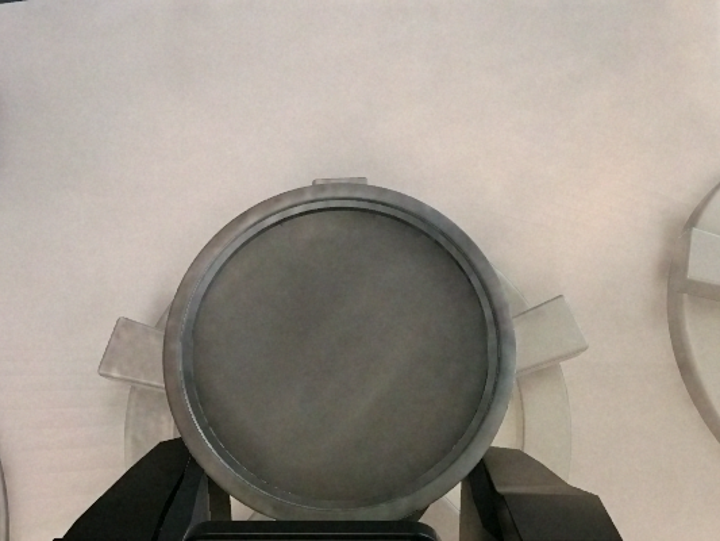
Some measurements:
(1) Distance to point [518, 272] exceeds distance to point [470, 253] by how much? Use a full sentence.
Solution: The offset in depth of point [518, 272] relative to point [470, 253] is 9.3 cm.
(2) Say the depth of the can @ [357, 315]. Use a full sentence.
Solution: Seen from the camera, the can @ [357, 315] lies at a depth of 13.4 cm.
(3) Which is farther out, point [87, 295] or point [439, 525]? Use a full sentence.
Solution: When point [87, 295] and point [439, 525] are compared by camera distance, the farther is point [87, 295].
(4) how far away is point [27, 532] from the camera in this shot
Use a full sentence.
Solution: The distance between the lens and point [27, 532] is 20.3 cm.
